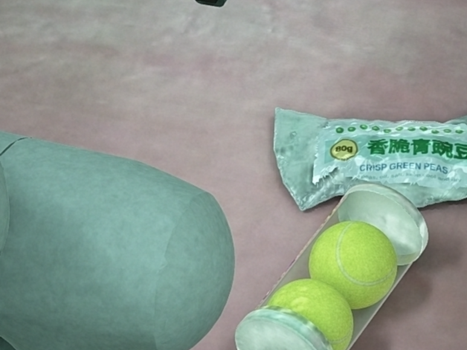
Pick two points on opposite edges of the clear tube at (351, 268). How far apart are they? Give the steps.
Physical span ≈ 7.2 cm
Edges: (310, 238), (388, 296)
Span in pixels = √((388 - 310)² + (296 - 238)²) = 97 px
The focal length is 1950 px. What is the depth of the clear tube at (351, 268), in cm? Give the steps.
Distance = focal length · physical span / span in pixels = 1950 · 7.2 / 97 = 144.7 cm
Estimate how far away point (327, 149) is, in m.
1.58
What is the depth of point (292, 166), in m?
1.58
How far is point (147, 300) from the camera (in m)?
1.01
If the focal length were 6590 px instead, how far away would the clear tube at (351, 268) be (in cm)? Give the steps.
Distance = focal length · physical span / span in pixels = 6590 · 7.2 / 97 = 489.2 cm
